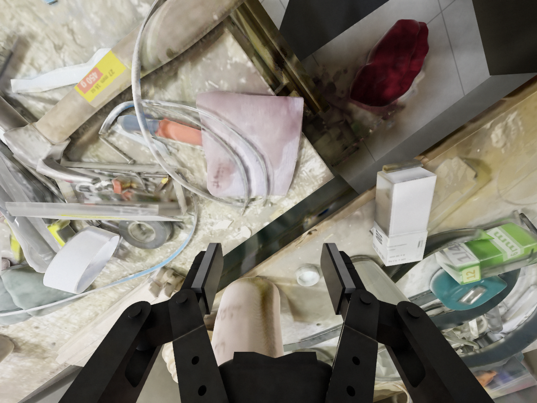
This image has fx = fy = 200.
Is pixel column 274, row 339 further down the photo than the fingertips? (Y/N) Y
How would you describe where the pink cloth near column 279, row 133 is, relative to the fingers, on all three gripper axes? Right by 10 millimetres / up by 57 millimetres / forward by 132 millimetres
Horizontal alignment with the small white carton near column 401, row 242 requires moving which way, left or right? Right
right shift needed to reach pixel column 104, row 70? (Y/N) N
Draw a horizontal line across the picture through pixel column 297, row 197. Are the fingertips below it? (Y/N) Y
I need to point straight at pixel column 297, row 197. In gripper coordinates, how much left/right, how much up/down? Right by 40 millimetres / down by 38 millimetres
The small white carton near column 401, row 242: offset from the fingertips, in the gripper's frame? Right by 133 millimetres / down by 37 millimetres / forward by 54 millimetres
